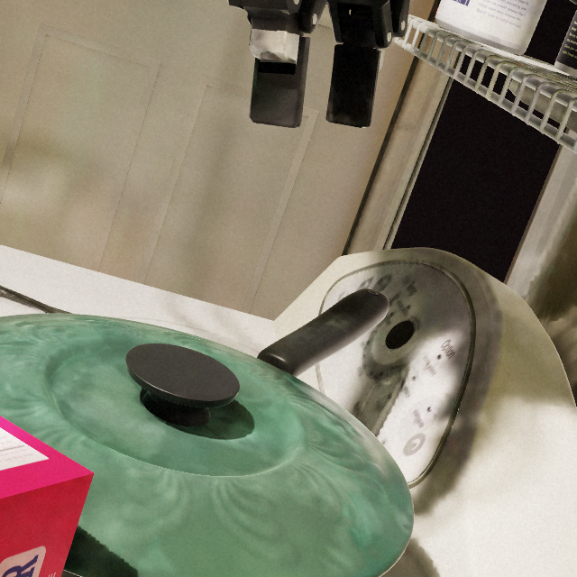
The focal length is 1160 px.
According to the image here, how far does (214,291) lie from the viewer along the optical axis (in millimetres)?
2227

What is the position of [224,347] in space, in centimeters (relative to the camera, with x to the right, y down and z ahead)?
(-3.5, 3.2, 63.2)

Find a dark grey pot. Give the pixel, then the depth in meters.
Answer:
(340, 325), 0.703 meters

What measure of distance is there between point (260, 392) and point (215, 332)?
17.09 inches

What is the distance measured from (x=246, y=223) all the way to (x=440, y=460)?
59.85 inches

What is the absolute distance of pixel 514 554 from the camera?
61.9 cm

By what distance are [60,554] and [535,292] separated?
1.028 m

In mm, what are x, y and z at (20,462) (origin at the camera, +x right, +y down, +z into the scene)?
(-89, 57, 385)

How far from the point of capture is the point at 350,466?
1.749 feet

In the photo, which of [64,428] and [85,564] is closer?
[85,564]

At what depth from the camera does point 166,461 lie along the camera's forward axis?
1.610 ft

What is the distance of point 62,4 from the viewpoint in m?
2.059

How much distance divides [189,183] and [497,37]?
51.07 inches

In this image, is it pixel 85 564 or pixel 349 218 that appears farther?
pixel 349 218

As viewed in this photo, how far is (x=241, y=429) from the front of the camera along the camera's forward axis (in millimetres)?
538

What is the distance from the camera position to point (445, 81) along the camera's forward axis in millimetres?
2132

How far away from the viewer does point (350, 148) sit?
2141 millimetres
